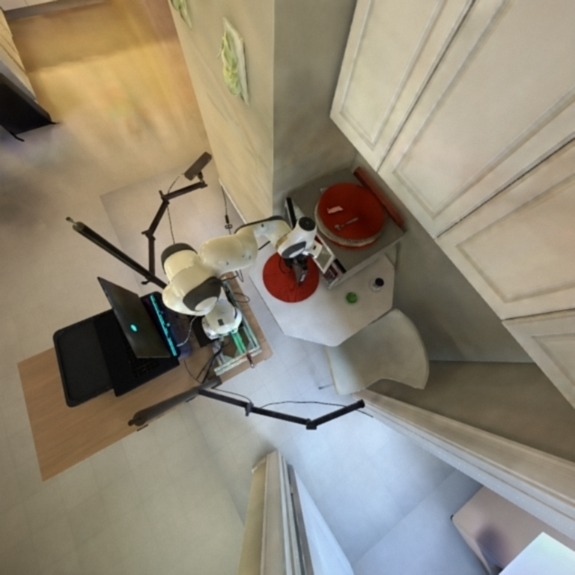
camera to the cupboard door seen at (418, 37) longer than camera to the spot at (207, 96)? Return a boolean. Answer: false
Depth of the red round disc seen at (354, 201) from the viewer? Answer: roughly 1.28 m
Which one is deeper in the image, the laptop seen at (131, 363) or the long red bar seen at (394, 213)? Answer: the long red bar
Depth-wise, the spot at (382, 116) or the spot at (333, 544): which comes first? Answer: the spot at (382, 116)
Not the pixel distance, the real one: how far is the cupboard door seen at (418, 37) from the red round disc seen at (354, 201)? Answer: roughly 0.73 m
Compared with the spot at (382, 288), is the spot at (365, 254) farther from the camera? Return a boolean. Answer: false
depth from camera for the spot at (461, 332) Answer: roughly 1.30 m
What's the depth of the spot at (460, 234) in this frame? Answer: roughly 0.71 m
